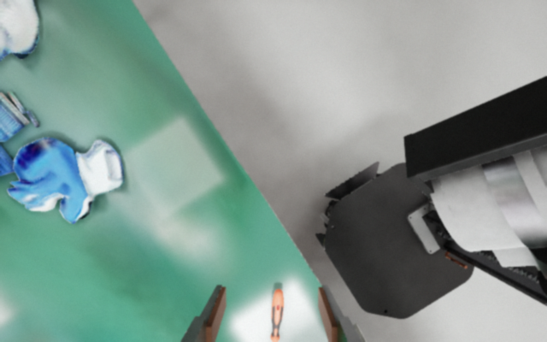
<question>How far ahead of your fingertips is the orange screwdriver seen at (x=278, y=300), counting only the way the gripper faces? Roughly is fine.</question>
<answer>Approx. 34 centimeters.</answer>
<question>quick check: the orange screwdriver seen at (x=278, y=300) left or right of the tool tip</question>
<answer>I'm going with right.</answer>
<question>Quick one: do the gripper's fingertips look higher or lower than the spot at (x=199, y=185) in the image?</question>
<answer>The gripper's fingertips are lower in the image.</answer>
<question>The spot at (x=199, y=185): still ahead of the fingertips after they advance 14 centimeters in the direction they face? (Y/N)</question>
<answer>Y.</answer>
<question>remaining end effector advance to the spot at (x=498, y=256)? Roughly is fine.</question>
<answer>4 centimeters along the approach axis.</answer>
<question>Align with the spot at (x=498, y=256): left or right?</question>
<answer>That's right.</answer>
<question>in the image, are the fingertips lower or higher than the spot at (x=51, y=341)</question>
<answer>The fingertips are higher in the image.</answer>
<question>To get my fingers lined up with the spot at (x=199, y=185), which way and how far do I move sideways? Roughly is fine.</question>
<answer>Something like 14 centimeters left.</answer>
